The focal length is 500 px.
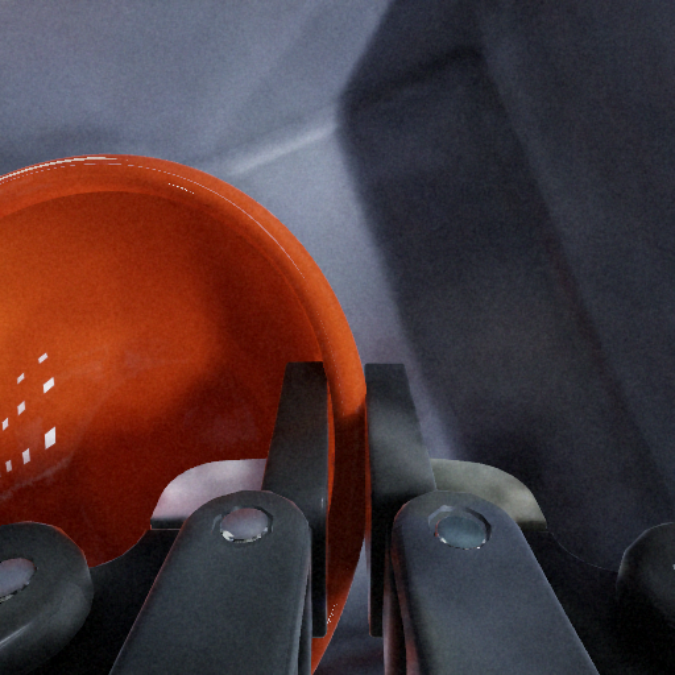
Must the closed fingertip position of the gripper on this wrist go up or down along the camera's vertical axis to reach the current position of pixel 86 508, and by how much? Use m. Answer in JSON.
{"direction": "down", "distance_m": 0.029}

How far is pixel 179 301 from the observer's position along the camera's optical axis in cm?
12.6

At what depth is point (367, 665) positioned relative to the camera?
0.437 ft

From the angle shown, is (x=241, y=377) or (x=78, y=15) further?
(x=241, y=377)

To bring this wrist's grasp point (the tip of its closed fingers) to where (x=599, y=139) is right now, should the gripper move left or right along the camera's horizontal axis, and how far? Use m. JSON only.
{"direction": "right", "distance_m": 0.051}

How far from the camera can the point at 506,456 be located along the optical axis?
0.439 ft

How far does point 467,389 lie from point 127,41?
113 millimetres

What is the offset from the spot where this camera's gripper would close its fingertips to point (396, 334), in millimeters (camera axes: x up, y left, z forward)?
(15, -15, 50)

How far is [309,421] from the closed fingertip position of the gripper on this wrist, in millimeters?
25

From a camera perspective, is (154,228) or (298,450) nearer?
(298,450)

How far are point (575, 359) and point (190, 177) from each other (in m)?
0.10

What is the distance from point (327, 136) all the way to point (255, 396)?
8.0cm

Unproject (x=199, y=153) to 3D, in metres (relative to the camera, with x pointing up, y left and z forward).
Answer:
(0.054, 0.040, 0.147)

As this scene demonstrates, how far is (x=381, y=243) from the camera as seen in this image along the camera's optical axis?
5.67 inches

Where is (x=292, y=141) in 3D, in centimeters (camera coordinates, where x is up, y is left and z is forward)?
(5.9, 1.4, 15.1)

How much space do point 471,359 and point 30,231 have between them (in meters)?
0.11

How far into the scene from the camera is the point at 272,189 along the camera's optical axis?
15.1cm

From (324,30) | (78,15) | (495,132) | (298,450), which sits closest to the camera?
(298,450)

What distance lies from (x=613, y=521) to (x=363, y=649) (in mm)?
74

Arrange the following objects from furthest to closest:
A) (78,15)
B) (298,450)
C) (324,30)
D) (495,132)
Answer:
(495,132) → (324,30) → (78,15) → (298,450)

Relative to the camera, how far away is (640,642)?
0.04 meters

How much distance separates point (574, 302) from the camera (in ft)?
0.43

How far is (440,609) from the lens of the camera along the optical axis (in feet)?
0.12

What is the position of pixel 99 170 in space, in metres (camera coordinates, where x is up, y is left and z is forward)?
(0.031, 0.044, 0.094)

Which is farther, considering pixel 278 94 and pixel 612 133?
pixel 278 94

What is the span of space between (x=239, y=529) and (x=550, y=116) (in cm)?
11.3

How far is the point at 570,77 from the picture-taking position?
0.336ft
